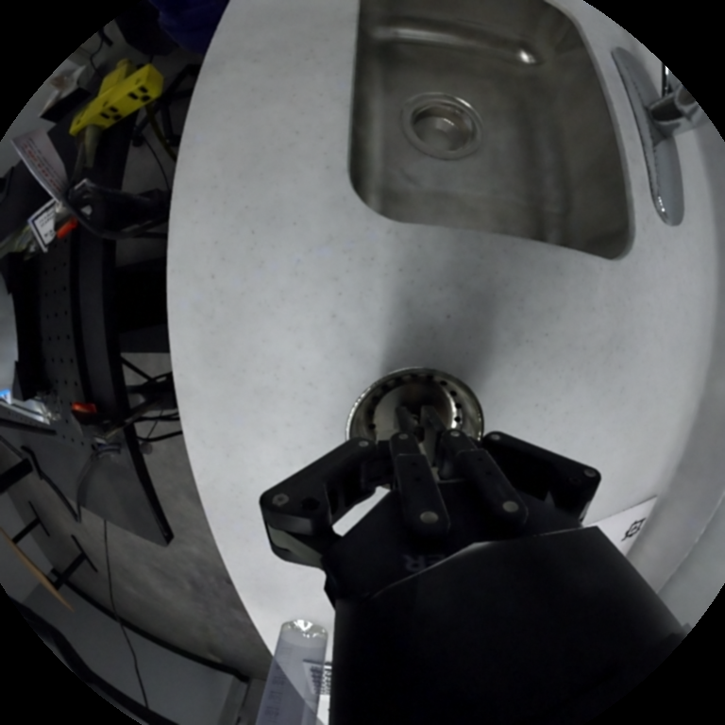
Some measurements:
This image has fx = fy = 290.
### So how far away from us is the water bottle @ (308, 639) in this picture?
That's 268 millimetres.

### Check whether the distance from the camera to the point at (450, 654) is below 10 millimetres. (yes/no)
No.

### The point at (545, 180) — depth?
291 millimetres from the camera.

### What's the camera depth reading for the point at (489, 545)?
41 millimetres, roughly.

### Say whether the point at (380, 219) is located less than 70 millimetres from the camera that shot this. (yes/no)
No.

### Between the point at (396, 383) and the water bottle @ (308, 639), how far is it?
About 391 millimetres.

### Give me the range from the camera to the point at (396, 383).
Close to 172 millimetres.

